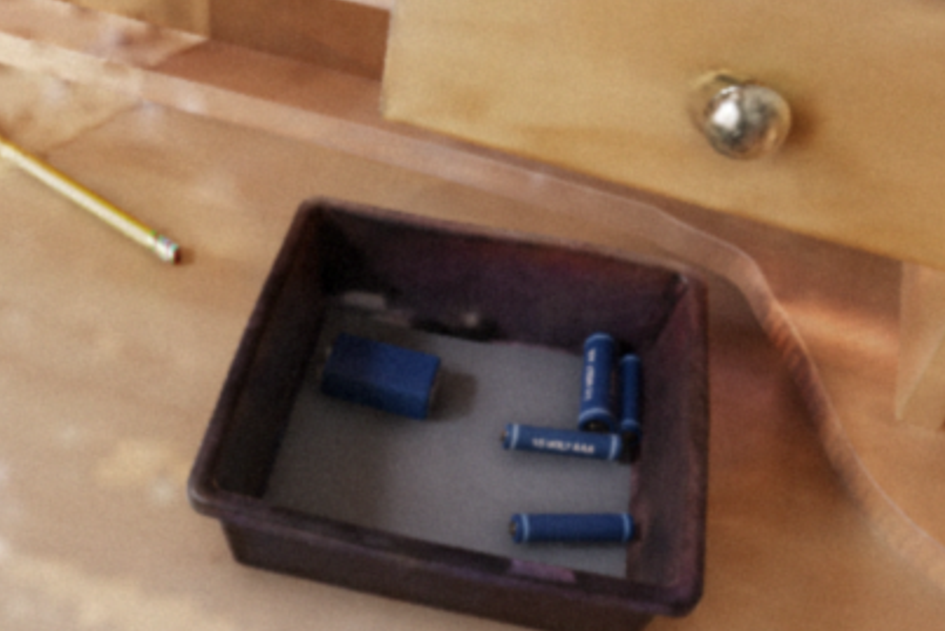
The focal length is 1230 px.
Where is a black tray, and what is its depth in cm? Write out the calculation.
Pixel: (357, 467)
Opposite edges: (229, 364), (707, 468)
Span in pixels = sqrt((707 - 229)^2 + (468 - 364)^2) = 489 px
Real span: about 17.2 cm
Depth = focal length * real span / span in pixels = 1230 * 17.2 / 489 = 43.3 cm
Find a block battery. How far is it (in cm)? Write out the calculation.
Pixel: (388, 388)
Opposite edges: (323, 360), (435, 390)
Span in pixels = sqrt((435 - 323)^2 + (390 - 360)^2) = 116 px
Real span: about 4.7 cm
Depth = focal length * real span / span in pixels = 1230 * 4.7 / 116 = 49.8 cm
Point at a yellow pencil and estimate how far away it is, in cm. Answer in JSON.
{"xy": [48, 174], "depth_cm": 59.0}
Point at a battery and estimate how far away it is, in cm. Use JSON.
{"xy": [596, 402], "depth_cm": 49.1}
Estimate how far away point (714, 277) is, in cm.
57.5
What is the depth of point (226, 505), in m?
0.401
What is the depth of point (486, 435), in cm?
49.6
